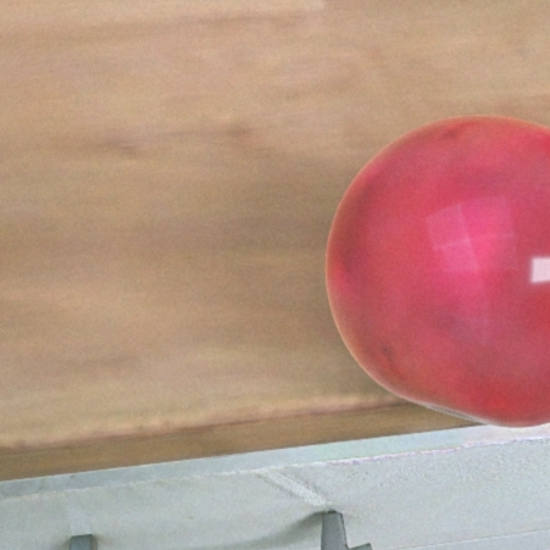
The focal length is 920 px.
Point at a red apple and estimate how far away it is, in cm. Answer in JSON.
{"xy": [420, 245], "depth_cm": 18.8}
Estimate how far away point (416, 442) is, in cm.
34.3
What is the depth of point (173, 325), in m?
0.26
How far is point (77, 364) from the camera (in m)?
0.25
